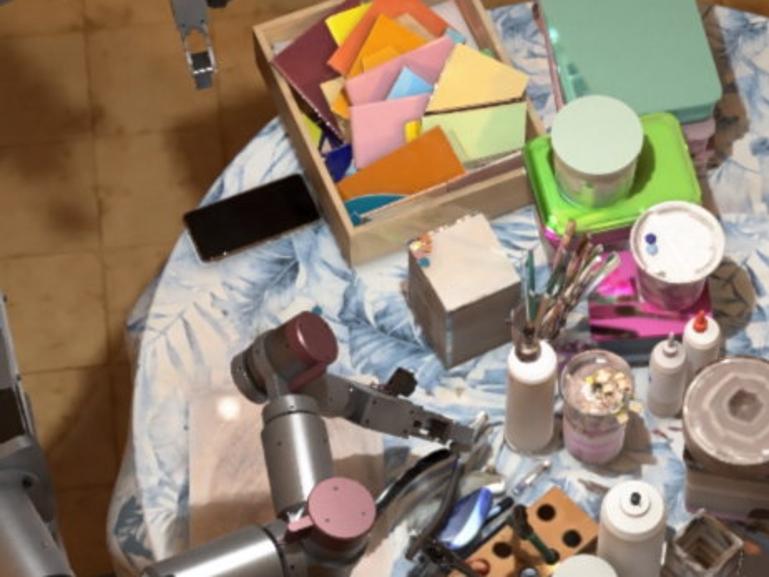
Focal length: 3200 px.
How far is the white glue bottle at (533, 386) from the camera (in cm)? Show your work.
Real size ≈ 5.8 cm
Opposite edges: (506, 385), (556, 387)
Size in the image = √((556 - 506)² + (387 - 385)²) = 50 px
Depth = focal length · real size / size in the image = 3200 · 5.8 / 50 = 371.2 cm
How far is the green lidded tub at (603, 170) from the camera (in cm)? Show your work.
Real size ≈ 13.5 cm
Opposite edges: (596, 95), (596, 207)
Size in the image = 207 - 95 = 112 px
Depth = focal length · real size / size in the image = 3200 · 13.5 / 112 = 385.7 cm
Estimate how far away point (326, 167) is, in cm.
404.5
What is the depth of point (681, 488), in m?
3.869
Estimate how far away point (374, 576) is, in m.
3.805
